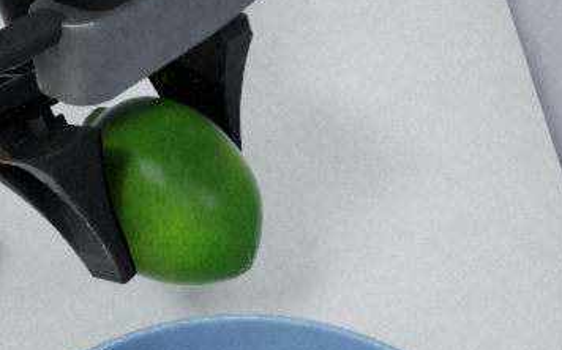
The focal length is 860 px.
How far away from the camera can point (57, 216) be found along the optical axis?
0.331 m

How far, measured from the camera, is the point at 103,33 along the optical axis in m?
0.215

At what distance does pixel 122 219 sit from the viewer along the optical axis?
12.71 inches

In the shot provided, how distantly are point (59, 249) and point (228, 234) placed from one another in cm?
15.6

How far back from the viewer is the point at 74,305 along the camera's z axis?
423 mm

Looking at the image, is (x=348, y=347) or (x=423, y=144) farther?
(x=423, y=144)

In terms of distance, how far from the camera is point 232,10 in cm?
25.8

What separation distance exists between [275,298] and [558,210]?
185 millimetres

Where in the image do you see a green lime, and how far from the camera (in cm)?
[210,216], 32.1 cm

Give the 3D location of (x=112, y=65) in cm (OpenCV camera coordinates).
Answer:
(-4.3, -2.8, 22.2)

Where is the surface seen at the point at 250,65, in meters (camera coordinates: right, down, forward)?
(-0.021, -0.074, 0.584)

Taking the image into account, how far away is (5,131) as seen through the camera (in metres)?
0.290

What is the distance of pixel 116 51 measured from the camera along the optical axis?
0.221m

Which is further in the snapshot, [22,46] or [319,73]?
[319,73]

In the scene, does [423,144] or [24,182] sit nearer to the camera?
[24,182]

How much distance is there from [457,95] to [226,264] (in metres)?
0.301

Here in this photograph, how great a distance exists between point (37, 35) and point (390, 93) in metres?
0.392

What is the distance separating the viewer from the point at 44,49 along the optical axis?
0.690 ft
